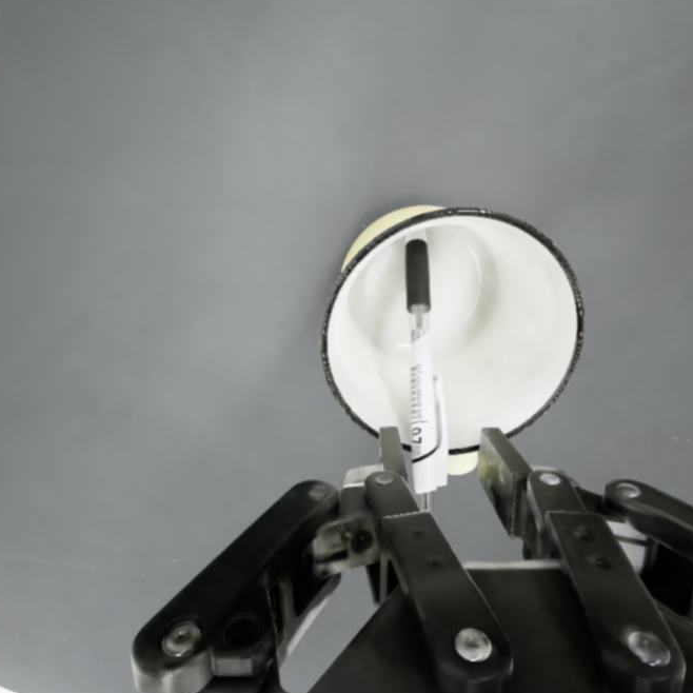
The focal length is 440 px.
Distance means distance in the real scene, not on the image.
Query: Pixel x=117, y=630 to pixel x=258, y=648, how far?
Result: 354 millimeters.
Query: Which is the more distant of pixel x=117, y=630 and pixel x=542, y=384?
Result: Pixel x=117, y=630.
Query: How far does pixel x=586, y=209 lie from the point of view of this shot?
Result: 222 millimeters.
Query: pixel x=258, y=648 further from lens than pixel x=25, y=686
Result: Nope.
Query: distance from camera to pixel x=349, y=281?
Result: 154 millimeters.
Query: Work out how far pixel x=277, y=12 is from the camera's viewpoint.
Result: 192 millimeters.
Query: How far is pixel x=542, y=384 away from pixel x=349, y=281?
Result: 87 millimeters.
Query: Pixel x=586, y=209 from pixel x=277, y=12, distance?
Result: 176 millimeters.
